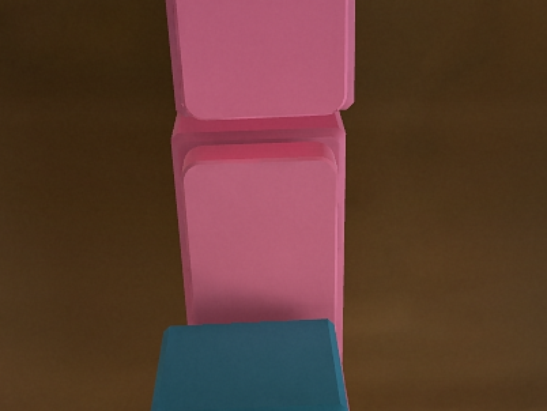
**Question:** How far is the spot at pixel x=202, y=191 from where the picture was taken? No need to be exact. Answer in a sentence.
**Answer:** I'd say 0.09 m.

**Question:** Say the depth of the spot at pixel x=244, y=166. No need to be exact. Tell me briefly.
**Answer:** Looks like 0.09 m.

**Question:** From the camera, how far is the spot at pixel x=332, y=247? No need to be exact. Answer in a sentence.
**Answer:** Its depth is about 0.09 m.

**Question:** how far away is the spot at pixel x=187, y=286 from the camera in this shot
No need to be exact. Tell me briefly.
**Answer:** Close to 0.10 m.

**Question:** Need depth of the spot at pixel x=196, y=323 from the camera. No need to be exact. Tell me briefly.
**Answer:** Somewhere near 0.10 m.

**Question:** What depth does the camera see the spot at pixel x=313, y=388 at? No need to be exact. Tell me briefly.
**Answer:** 0.08 m, roughly.

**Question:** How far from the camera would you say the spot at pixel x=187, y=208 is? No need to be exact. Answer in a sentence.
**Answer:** I'd say 0.09 m.

